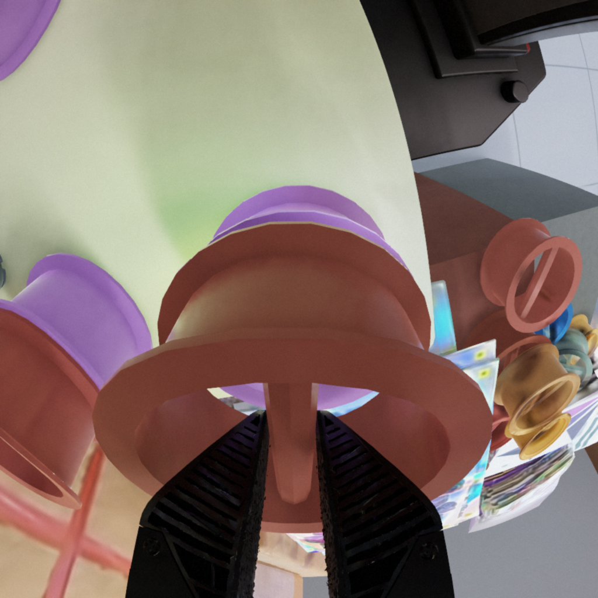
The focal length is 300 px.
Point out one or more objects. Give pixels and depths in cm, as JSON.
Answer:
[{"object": "tan plastic reel", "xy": [539, 369], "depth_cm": 28.0}, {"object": "red plastic reel", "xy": [555, 278], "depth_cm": 28.7}]

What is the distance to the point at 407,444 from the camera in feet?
0.34

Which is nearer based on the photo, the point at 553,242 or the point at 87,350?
the point at 87,350

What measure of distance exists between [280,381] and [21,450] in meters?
0.14

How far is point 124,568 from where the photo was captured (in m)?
0.23

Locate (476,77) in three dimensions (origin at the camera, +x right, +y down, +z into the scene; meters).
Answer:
(0.386, -0.480, 0.443)

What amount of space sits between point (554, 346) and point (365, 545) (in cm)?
41.3

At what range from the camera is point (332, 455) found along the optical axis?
0.07 m

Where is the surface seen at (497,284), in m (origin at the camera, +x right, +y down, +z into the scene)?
(0.232, -0.017, 0.298)

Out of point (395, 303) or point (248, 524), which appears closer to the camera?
point (248, 524)

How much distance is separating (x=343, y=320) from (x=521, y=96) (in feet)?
2.39

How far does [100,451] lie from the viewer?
0.29 meters

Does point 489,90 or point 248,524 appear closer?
point 248,524

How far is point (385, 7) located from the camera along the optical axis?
14.94 inches

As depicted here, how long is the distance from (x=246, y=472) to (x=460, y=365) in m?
0.26

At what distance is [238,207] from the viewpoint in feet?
0.53

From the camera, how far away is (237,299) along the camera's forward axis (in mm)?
74

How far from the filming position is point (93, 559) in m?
0.20
